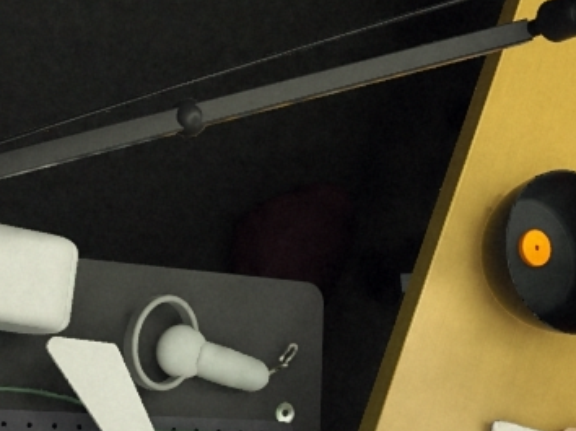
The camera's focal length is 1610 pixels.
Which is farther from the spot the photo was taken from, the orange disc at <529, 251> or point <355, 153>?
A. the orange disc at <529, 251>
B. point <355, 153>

B

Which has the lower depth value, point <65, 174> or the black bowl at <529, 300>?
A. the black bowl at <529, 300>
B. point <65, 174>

A

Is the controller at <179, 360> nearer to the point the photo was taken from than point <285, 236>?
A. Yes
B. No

A

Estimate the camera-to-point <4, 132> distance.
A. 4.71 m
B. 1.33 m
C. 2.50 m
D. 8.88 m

C

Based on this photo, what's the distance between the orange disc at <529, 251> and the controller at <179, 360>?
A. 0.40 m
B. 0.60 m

A

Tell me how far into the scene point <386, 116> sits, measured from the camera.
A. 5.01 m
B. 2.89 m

B

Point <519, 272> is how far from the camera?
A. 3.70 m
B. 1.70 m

B

